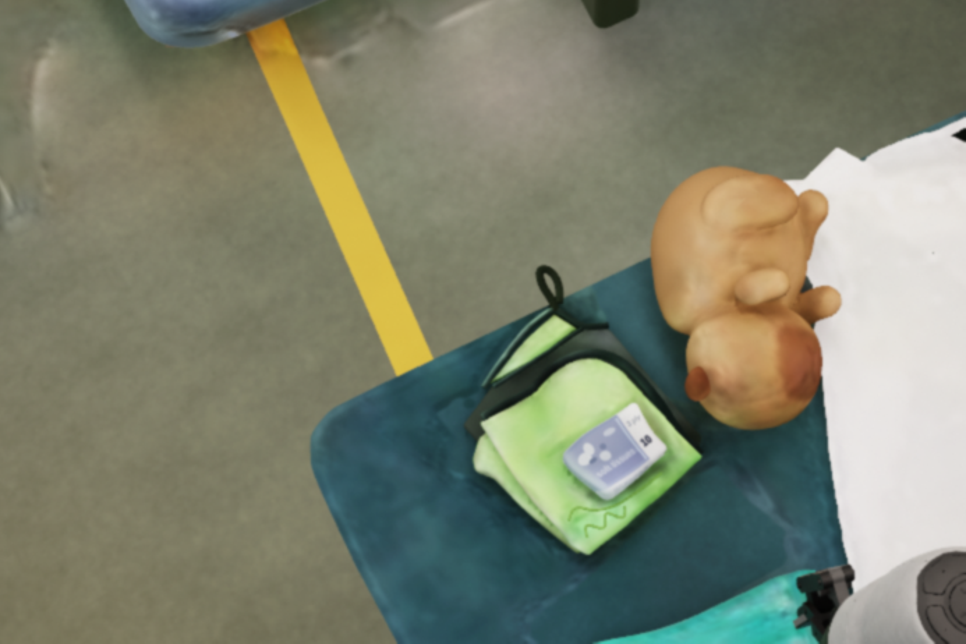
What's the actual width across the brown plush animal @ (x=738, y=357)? 14 cm
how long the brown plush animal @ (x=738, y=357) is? 21 cm
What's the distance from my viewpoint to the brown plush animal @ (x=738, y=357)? 202 cm
